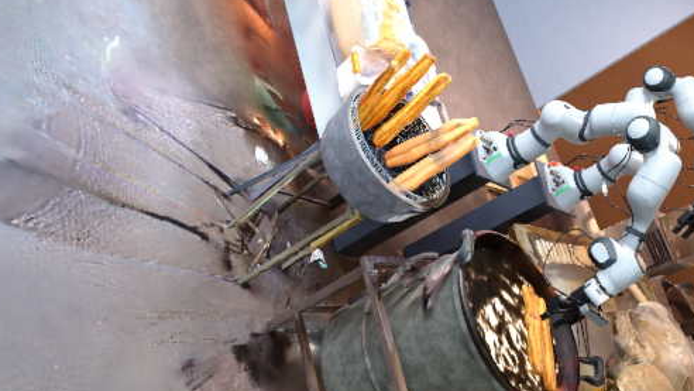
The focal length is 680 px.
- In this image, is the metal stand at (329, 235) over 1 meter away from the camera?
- Yes.
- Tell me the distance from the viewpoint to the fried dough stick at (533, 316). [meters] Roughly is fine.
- 2.3 meters.
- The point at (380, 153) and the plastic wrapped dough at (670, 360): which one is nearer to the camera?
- The point at (380, 153).
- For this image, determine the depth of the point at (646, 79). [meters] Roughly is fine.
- 2.7 meters.
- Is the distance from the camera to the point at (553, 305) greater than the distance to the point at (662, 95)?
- No.
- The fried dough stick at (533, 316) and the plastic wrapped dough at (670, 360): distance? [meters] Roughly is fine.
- 1.0 meters.
